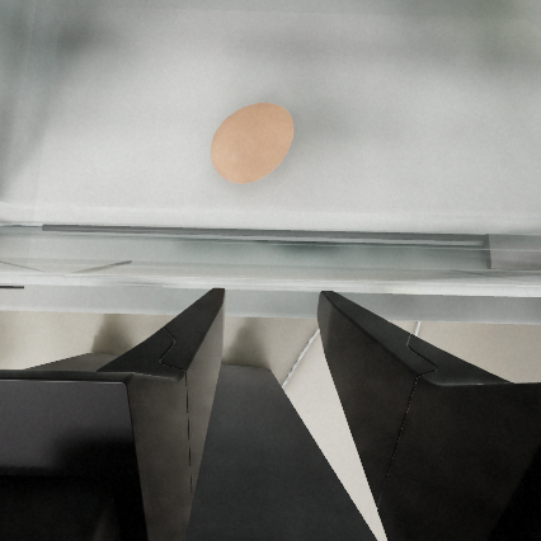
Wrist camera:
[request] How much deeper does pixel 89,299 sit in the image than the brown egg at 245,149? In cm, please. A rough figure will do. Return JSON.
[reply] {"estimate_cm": 6}
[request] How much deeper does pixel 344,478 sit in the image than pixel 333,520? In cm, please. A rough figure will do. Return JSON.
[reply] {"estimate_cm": 64}
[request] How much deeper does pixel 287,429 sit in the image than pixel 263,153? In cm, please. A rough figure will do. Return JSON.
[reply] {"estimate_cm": 23}
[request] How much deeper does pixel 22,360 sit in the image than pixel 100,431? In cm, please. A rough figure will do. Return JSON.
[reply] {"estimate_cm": 79}
